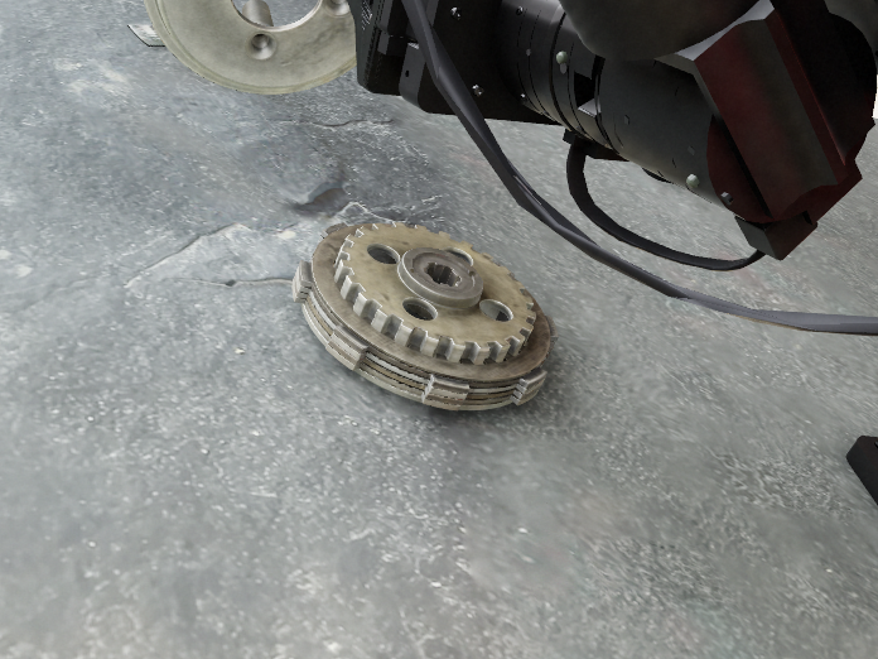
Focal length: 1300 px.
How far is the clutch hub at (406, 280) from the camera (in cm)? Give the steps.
Actual size ≈ 8.8 cm
Edges: (339, 252), (529, 334)
Size in the image = √((529 − 339)² + (334 − 252)²) = 207 px
Distance from the camera = focal length × actual size ÷ size in the image = 1300 × 8.8 ÷ 207 = 55.3 cm
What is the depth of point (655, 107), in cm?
34.8
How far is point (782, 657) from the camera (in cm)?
47.8
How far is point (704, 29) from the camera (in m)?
0.315
